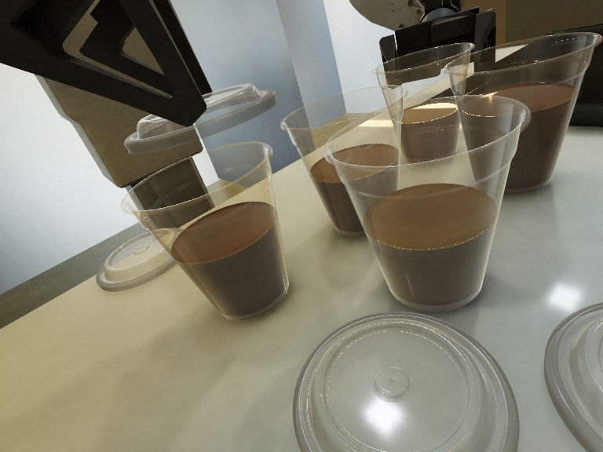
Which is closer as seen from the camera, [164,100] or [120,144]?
[164,100]

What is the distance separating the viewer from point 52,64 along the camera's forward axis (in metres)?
0.14

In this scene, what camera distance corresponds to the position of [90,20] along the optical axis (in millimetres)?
491

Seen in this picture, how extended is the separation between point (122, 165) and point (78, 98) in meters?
0.11

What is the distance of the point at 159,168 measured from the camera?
59.8 centimetres

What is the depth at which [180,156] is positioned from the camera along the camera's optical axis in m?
0.61

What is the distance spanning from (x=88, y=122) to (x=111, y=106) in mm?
43

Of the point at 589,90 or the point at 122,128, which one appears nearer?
the point at 589,90

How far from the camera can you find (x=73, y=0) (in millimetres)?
131

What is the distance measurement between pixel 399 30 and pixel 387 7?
0.386ft

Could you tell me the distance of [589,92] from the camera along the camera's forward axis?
1.253 ft

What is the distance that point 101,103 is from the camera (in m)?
0.52

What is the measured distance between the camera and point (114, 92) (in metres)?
0.15

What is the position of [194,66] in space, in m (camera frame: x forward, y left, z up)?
(0.225, 0.071, 0.106)

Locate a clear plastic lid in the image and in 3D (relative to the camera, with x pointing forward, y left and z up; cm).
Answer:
(232,109), at (17.8, 3.6, 6.1)

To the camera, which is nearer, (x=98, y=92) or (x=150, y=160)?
(x=98, y=92)

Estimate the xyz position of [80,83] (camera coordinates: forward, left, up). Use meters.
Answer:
(0.145, 0.094, 0.061)

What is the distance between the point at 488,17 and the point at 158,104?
0.41 meters
